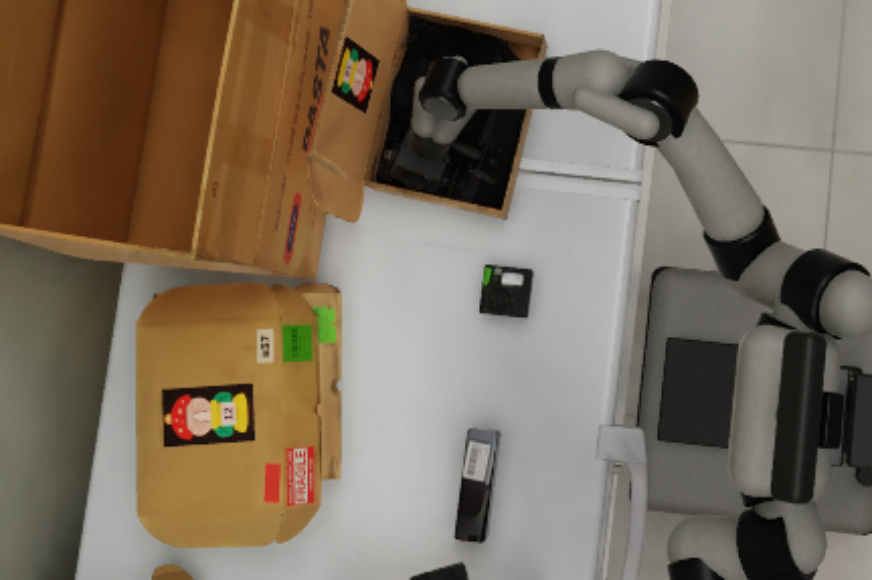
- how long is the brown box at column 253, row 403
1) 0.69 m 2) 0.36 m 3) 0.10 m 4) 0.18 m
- 2)
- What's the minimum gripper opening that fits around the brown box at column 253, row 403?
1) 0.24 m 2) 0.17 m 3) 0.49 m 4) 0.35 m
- 1)
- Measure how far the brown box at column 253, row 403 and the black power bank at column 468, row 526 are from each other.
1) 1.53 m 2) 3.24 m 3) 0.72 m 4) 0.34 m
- 4)
